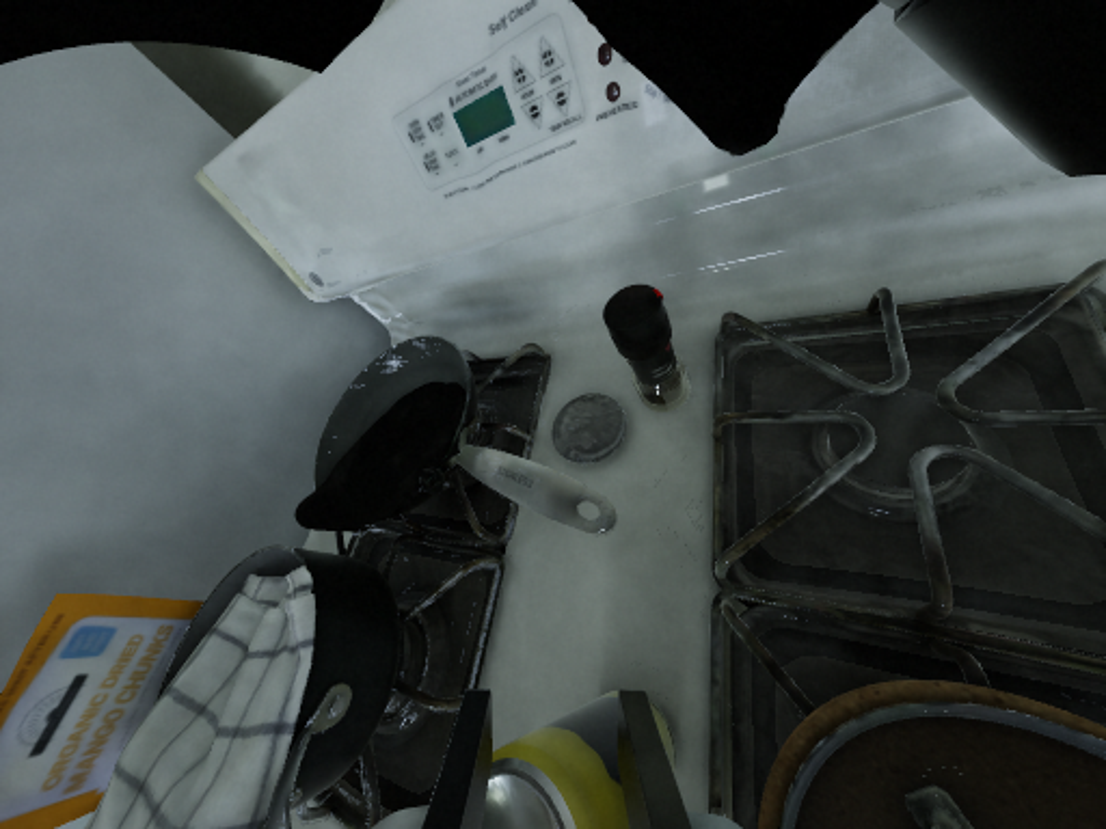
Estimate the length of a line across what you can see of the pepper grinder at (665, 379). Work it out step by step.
True size ≈ 4.2 cm
Endpoints: (637, 391), (687, 371)
Apparent size = sqrt((687 - 637)^2 + (391 - 371)^2) = 54 px
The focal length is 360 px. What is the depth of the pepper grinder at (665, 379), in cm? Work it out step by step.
Distance from the camera = focal length * true size / apparent size = 360 * 4.2 / 54 = 28.0 cm
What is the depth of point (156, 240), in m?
0.364
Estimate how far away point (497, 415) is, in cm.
43.0
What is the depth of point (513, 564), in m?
0.323
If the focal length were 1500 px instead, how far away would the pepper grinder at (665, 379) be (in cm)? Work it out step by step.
Distance from the camera = focal length * true size / apparent size = 1500 * 4.2 / 54 = 116.7 cm
